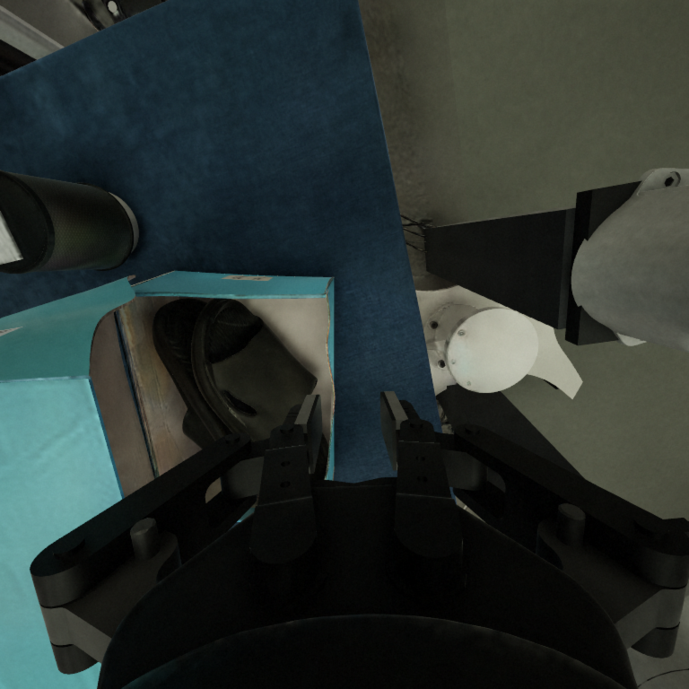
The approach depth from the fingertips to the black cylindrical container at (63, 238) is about 0.125 metres.
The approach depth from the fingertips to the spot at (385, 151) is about 0.206 metres.
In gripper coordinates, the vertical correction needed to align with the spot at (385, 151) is 0.205 metres up.
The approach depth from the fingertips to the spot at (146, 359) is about 0.160 metres.
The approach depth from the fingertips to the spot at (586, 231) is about 0.196 metres.
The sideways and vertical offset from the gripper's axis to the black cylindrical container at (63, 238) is 0.244 metres left and 0.105 metres up.
